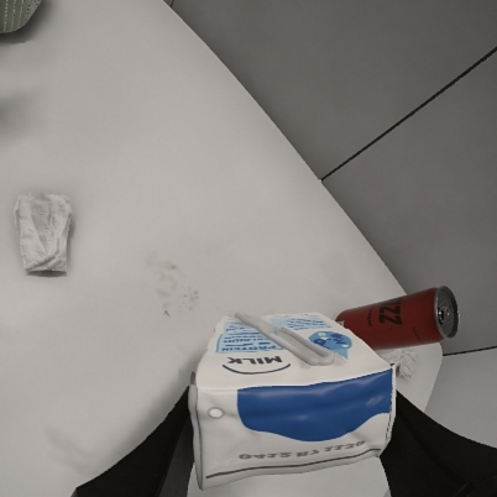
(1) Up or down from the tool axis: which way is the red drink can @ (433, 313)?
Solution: down
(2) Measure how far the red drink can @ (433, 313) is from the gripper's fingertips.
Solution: 198 mm
